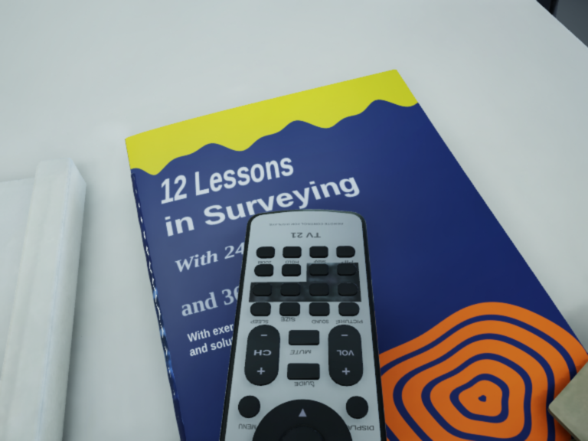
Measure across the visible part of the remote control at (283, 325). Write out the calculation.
Physical span: about 4.9 cm
Endpoints: (234, 325), (375, 325)
Span in the image = 375 - 234 = 141 px
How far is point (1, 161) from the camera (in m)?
0.382
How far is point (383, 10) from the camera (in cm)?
46.4
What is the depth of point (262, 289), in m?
0.191
